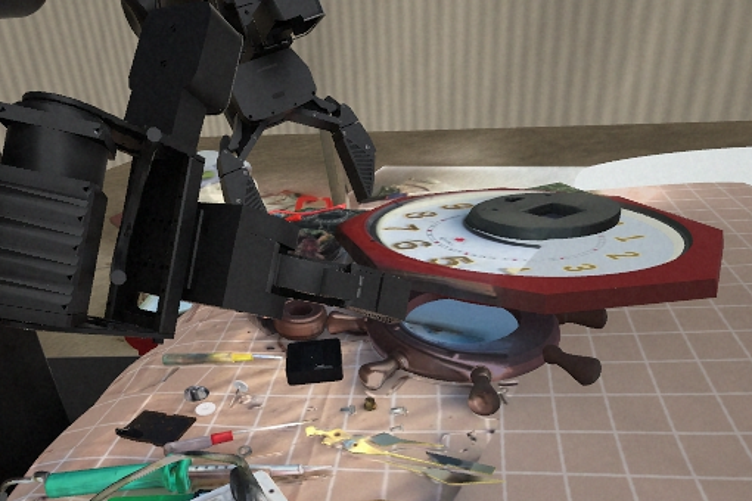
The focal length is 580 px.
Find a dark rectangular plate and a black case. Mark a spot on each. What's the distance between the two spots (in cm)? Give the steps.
Dark rectangular plate: at (158, 431), depth ~ 52.6 cm
Black case: at (300, 377), depth ~ 56.8 cm
Gap in the image plane ~ 13.5 cm
Depth gap = 56.8 - 52.6 = 4.2 cm
Total distance = sqrt(gap in the image plane**2 + depth gap**2) = sqrt(13.5**2 + 4.2**2) = 14.1 cm
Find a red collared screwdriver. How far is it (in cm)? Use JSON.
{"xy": [214, 438], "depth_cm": 49.5}
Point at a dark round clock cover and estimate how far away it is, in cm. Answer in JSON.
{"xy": [528, 218], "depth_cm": 71.2}
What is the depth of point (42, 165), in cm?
23.1
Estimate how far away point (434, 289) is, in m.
0.572
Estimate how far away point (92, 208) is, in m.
0.237
